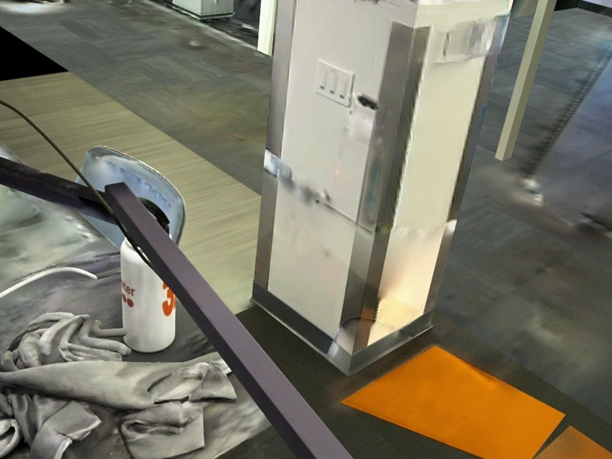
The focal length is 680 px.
What is the distance between the camera and the surface at 323,458?
(1) 0.618 m
(2) 0.269 m
(3) 0.408 m
-> 3
Depth estimate for the grey cloth @ 160,400, please.
(1) 1.600 m
(2) 1.063 m
-> 2
Would you say the white power cable @ 96,277 is behind the surface at 121,190, depth-wise, from the camera's view?
(1) Yes
(2) No
-> 1
Can you tell if the surface at 11,410 is closer to the camera than the surface at 152,305?
(1) Yes
(2) No
-> 1
closest to cam between the surface at 3,229 and the surface at 88,403?
(1) the surface at 88,403
(2) the surface at 3,229
-> 1
